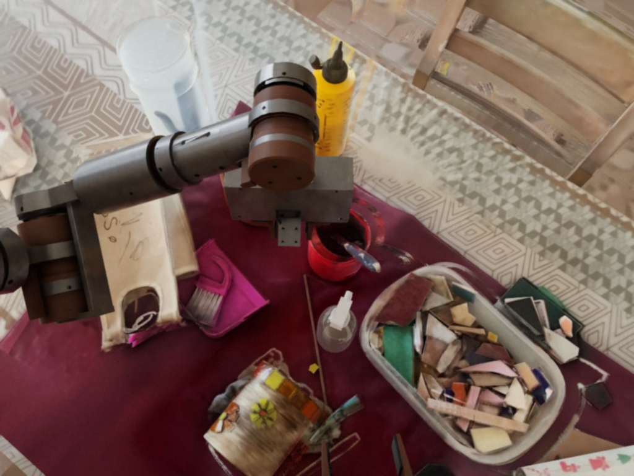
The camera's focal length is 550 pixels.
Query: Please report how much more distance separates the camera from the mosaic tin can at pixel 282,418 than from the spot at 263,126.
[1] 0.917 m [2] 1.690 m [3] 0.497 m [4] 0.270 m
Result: [4]
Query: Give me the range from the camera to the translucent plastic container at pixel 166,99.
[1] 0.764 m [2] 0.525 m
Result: [1]
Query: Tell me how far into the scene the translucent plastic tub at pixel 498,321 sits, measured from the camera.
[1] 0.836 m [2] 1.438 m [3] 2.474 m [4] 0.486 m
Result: [1]
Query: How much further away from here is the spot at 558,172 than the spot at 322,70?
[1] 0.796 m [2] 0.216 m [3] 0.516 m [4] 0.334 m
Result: [4]
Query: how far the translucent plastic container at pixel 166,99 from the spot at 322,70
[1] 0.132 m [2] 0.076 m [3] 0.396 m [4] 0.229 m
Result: [4]
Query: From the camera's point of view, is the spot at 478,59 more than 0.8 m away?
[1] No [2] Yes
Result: [2]
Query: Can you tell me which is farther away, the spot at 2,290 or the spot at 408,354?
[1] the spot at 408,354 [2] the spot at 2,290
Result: [1]
